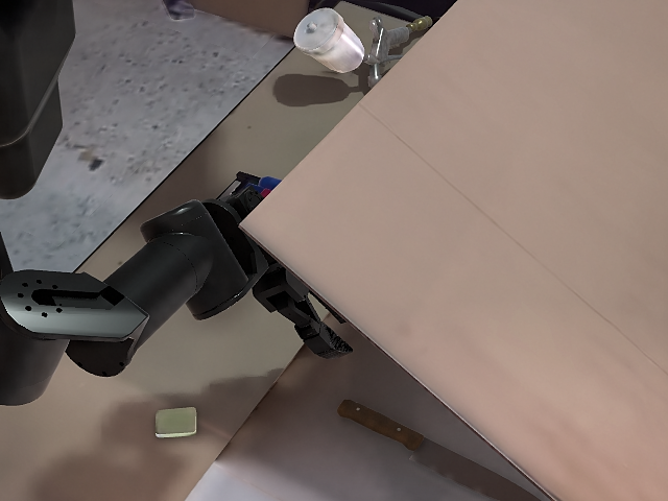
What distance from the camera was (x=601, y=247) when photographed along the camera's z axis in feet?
3.701

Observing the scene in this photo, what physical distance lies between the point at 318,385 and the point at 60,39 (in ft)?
1.839

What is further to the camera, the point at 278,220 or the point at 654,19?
the point at 654,19

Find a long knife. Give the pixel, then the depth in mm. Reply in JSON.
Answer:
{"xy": [457, 470], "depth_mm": 1325}

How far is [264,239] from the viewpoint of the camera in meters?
0.968

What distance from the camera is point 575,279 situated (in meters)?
1.095

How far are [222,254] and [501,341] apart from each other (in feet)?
1.102

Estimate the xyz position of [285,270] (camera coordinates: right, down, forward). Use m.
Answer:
(-0.059, 0.025, 1.295)

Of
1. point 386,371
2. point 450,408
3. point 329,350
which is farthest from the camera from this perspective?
point 386,371

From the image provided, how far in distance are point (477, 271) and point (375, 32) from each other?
36.77 inches

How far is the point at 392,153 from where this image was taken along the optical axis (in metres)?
1.071

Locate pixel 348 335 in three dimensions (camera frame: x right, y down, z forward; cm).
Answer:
(2.0, 11.8, 148.2)

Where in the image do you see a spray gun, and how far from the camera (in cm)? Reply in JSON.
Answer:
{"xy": [349, 53], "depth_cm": 183.4}

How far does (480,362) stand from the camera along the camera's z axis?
1.003 m

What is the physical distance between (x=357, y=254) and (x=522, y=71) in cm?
34.1

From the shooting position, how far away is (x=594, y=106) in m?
1.219

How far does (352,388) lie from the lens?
1.421m

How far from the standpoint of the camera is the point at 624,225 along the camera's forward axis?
1156 millimetres

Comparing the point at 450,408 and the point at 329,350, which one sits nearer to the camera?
the point at 450,408
